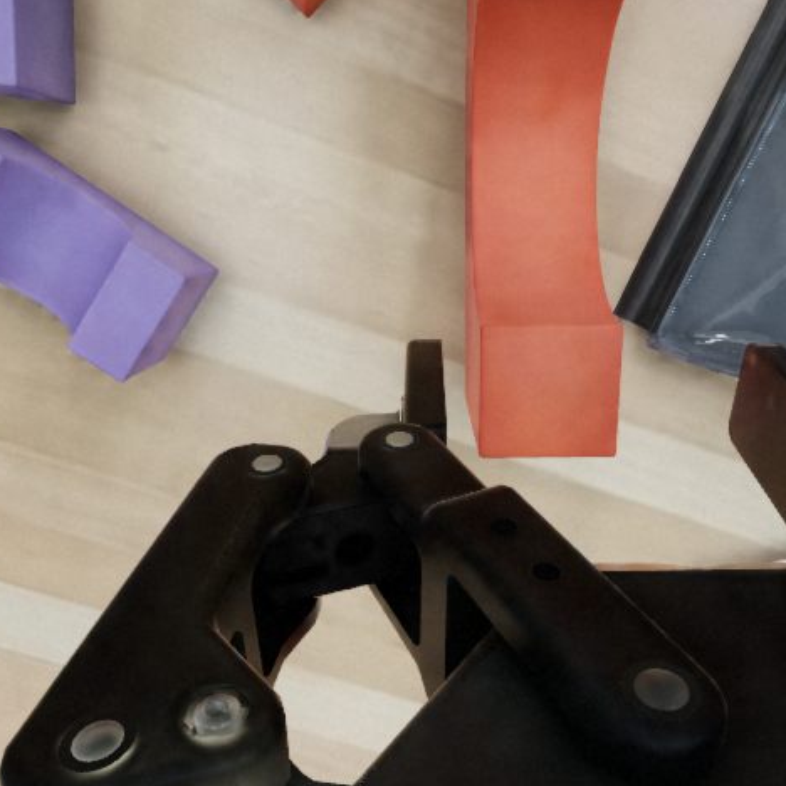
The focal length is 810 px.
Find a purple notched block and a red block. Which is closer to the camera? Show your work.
Purple notched block: at (94, 241), depth ≈ 24.4 cm
Red block: at (560, 370), depth ≈ 20.5 cm
Comparison: 20.5 < 24.4
Closer: red block
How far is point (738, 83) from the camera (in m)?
0.255
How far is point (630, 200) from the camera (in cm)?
26.7
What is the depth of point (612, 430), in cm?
21.0
